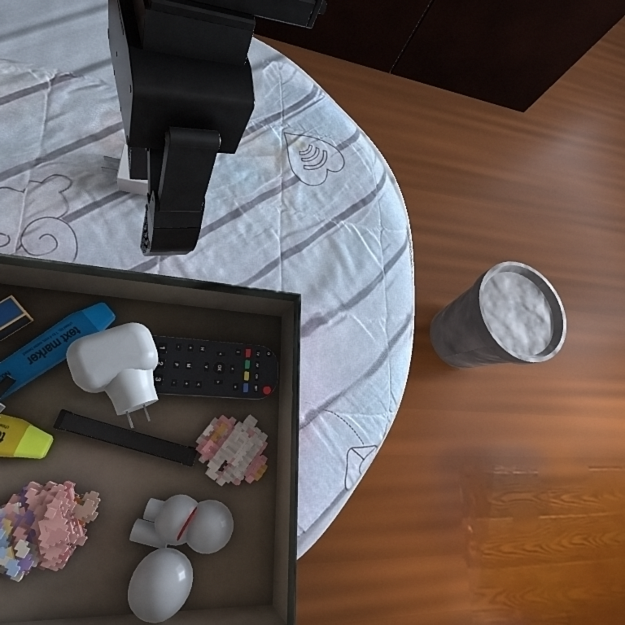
Please compute the straight-line distance between point x=72, y=356 and the black remote control located at x=203, y=363. Round it.
~10 cm
Check whether the distance from the camera to the black strip located at x=110, y=433 is below 20 cm.
no
Could you check which is nearer to the camera, the white plug-in appliance located at x=131, y=344 or the black remote control located at x=203, y=363?
the white plug-in appliance
Checking: how far is point x=180, y=407 from my camera right now? Round it.
~35 cm
Need to know the nearer one: point x=207, y=381 or point x=15, y=570.
point x=15, y=570
Where along the depth axis is the white figurine located at x=172, y=569, counting from the camera? Round it.
~29 cm
Quick one: depth of point x=87, y=409? Round it.
~33 cm
Camera distance of point x=216, y=301? Round it.
~37 cm
